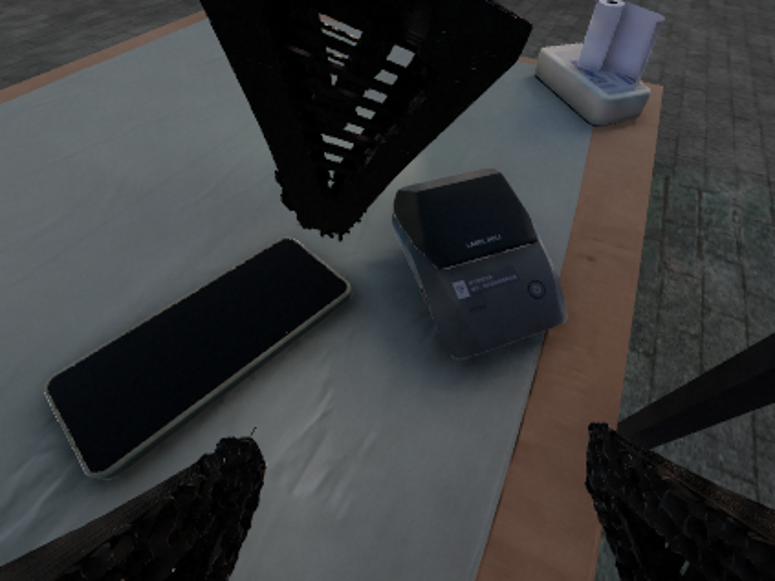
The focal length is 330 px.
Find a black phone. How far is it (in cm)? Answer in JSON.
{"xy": [235, 310], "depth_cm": 22.0}
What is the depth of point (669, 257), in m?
0.982
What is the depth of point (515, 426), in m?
0.194
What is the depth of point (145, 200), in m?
0.294
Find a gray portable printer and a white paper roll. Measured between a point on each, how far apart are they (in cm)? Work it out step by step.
Gray portable printer: at (475, 279), depth ≈ 19.8 cm
White paper roll: at (612, 30), depth ≈ 35.8 cm
Gap across the image ≈ 33.6 cm
Depth gap = 35.8 - 19.8 = 16.0 cm
Distance = sqrt(gap across the image^2 + depth gap^2) = sqrt(33.6^2 + 16.0^2) = 37.2 cm
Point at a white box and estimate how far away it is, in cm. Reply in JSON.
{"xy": [614, 99], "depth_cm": 35.4}
